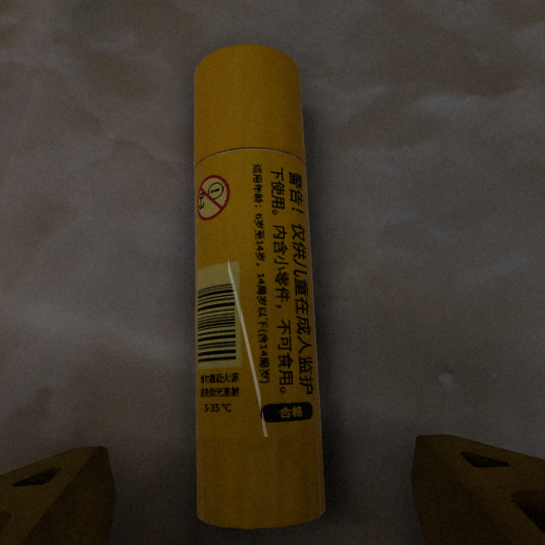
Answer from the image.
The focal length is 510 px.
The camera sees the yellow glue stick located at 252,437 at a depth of nine centimetres.
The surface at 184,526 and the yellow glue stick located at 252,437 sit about four centimetres from each other.
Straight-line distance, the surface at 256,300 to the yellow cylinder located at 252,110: four centimetres.
